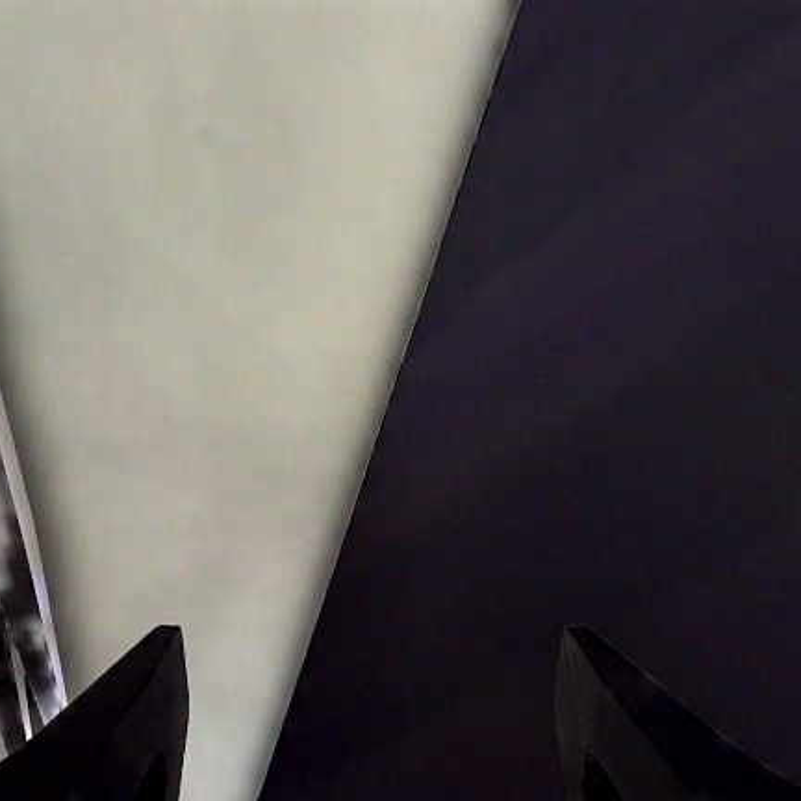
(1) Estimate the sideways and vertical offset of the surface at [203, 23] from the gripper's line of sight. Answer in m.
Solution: 0.02 meters to the left, then 0.07 meters up
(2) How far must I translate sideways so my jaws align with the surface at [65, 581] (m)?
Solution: 0.05 meters to the left
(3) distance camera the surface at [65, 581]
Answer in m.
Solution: 0.16 meters
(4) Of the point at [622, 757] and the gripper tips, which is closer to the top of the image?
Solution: the gripper tips
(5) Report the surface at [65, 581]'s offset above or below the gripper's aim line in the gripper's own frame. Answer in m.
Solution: 0.02 meters down
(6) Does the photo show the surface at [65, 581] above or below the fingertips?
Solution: above
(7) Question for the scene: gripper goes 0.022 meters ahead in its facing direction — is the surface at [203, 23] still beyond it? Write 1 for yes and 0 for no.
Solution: 1
